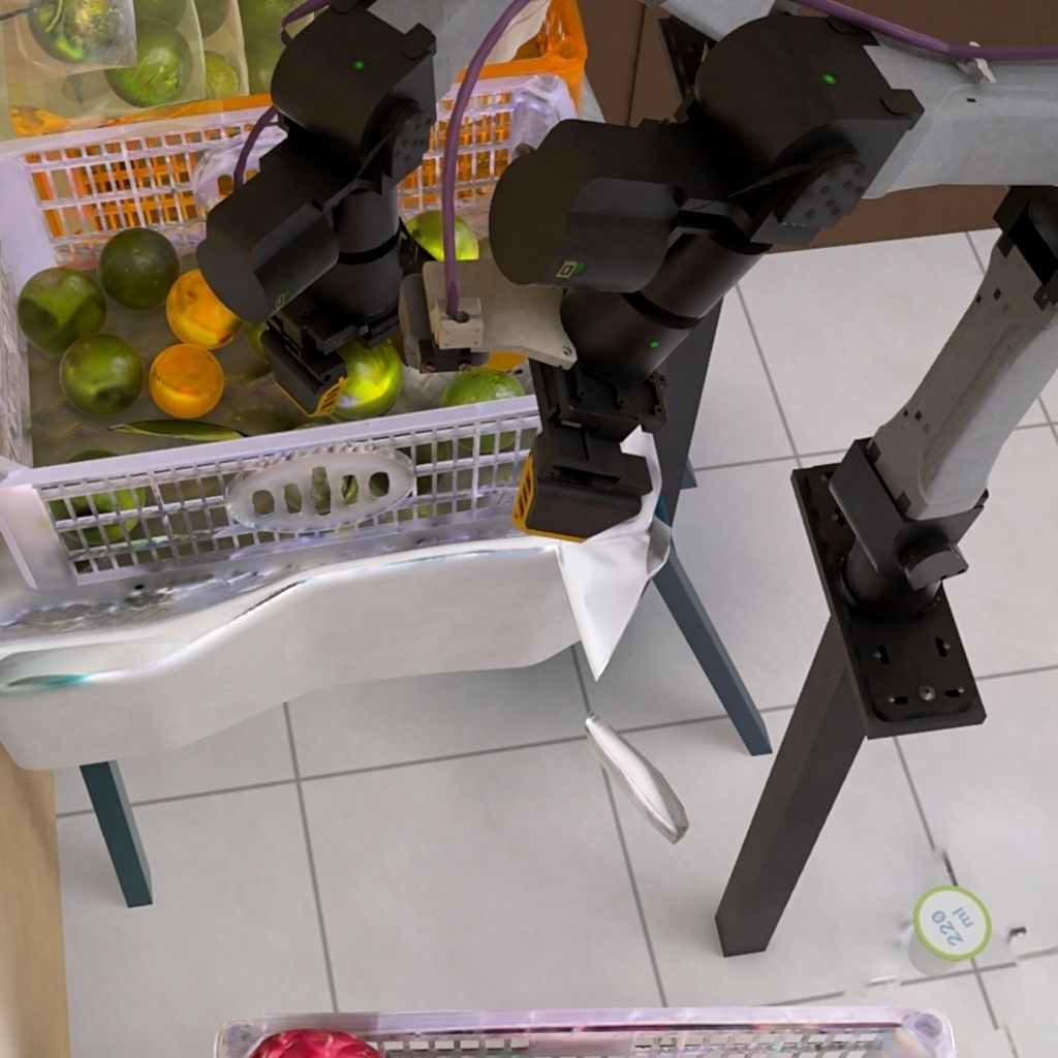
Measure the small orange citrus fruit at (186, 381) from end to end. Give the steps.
Actual span ≈ 5.2 cm
Edges: (148, 381), (224, 381)
Span in the image = 224 − 148 = 76 px
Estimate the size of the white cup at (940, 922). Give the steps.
Actual span ≈ 7.1 cm
Edges: (924, 893), (962, 959)
Span in the image = √((962 − 924)² + (959 − 893)²) = 76 px
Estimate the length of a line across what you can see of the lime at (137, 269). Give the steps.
Actual span ≈ 6.0 cm
Edges: (118, 305), (158, 232)
Span in the image = √((158 − 118)² + (305 − 232)²) = 83 px
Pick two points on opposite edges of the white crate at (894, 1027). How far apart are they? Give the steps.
Actual span ≈ 46.6 cm
Edges: (216, 1031), (951, 1031)
Span in the image = 951 − 216 = 735 px
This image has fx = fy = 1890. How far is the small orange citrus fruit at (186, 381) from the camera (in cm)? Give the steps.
Depth = focal length × actual span / span in the image = 1890 × 5.2 / 76 = 129.3 cm
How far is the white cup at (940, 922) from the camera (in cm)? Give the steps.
Depth = focal length × actual span / span in the image = 1890 × 7.1 / 76 = 176.6 cm
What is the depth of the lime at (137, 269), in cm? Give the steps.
Depth = focal length × actual span / span in the image = 1890 × 6.0 / 83 = 136.6 cm
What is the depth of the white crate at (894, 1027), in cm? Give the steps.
Depth = focal length × actual span / span in the image = 1890 × 46.6 / 735 = 119.8 cm
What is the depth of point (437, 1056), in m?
1.227
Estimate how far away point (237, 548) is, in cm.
126.5
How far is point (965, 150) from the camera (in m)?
0.856
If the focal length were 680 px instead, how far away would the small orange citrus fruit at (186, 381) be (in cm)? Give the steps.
Depth = focal length × actual span / span in the image = 680 × 5.2 / 76 = 46.5 cm
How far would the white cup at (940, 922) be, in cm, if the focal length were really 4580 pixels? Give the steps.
Depth = focal length × actual span / span in the image = 4580 × 7.1 / 76 = 427.9 cm
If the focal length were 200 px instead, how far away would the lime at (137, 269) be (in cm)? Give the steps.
Depth = focal length × actual span / span in the image = 200 × 6.0 / 83 = 14.5 cm
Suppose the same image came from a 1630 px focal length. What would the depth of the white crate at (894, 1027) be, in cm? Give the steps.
Depth = focal length × actual span / span in the image = 1630 × 46.6 / 735 = 103.3 cm
